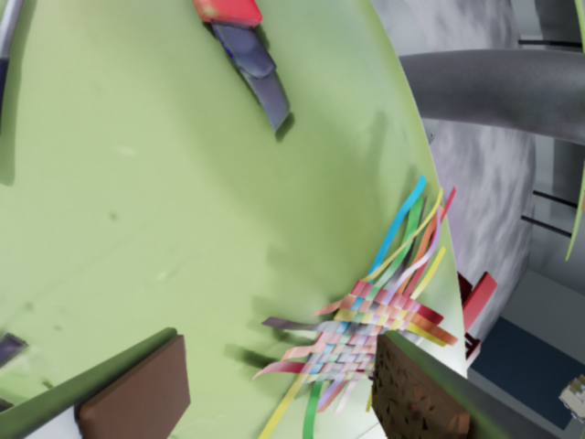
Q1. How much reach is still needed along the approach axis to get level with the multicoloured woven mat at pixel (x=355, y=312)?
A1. 19.4 centimetres.

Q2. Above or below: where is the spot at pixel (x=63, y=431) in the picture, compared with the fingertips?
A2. Below.

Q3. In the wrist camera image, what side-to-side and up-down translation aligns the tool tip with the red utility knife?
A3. Left 2.3 centimetres and up 15.0 centimetres.

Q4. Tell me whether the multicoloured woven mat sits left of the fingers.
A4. No.

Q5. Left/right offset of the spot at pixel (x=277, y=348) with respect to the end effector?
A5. Left 0.9 centimetres.

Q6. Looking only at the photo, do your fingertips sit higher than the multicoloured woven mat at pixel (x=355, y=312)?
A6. No.

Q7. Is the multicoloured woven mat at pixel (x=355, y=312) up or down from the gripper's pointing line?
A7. Down.

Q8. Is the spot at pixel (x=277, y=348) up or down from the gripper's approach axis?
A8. Down.

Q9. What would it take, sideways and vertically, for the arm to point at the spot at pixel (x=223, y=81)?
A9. Left 3.6 centimetres and up 13.2 centimetres.

